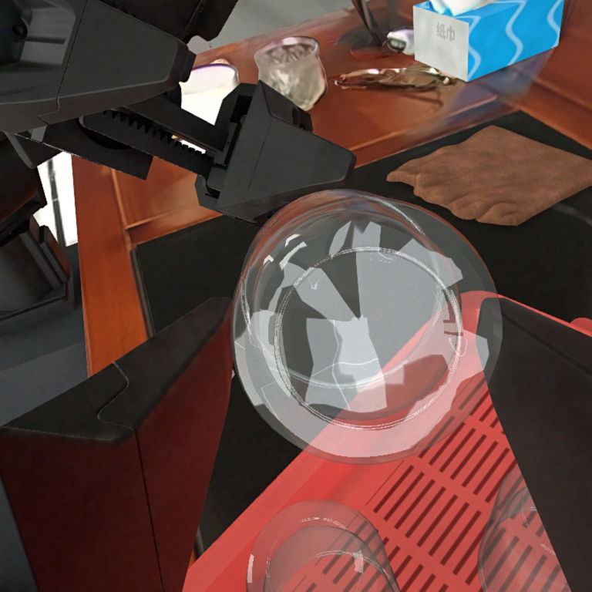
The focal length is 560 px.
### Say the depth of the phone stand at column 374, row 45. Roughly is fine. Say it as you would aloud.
seventy-two centimetres

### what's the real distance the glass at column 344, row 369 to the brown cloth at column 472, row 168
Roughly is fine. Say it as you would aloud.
forty-three centimetres

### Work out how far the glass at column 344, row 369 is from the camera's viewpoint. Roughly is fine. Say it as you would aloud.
ten centimetres

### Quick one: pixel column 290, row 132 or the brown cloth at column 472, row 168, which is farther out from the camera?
the brown cloth at column 472, row 168

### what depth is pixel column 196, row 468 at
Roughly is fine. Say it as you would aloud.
eight centimetres

